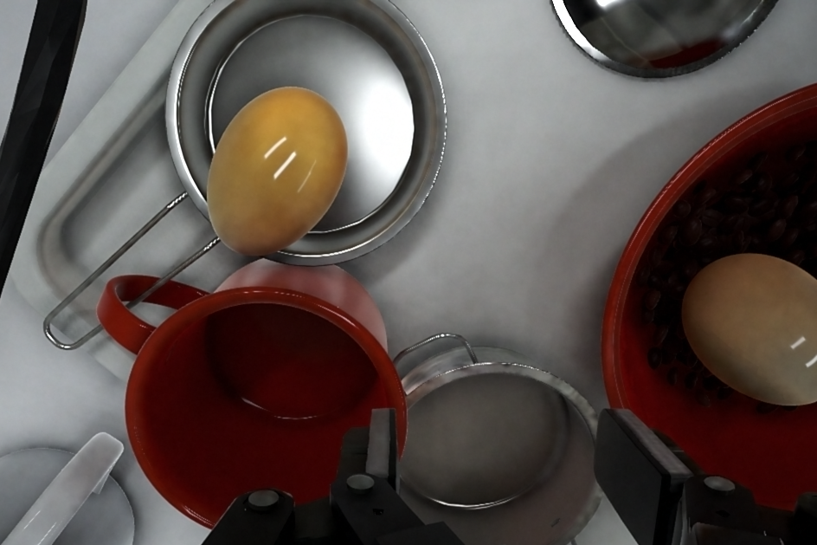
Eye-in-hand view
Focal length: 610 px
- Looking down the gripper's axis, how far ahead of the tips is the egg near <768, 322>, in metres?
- ~0.034 m
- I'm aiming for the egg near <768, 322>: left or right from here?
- right
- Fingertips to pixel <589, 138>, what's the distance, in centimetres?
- ~14.3 cm
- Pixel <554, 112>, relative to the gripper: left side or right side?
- right
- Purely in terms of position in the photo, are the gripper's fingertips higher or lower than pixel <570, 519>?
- higher
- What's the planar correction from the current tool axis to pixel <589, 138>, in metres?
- 0.054 m to the right, then 0.080 m up
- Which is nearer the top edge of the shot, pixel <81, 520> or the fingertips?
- the fingertips
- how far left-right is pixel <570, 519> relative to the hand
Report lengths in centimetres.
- 5.1 cm to the right
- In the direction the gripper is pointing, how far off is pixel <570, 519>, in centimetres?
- ~7.3 cm
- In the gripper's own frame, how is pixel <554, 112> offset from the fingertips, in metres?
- 0.039 m to the right, then 0.090 m up, then 0.105 m forward
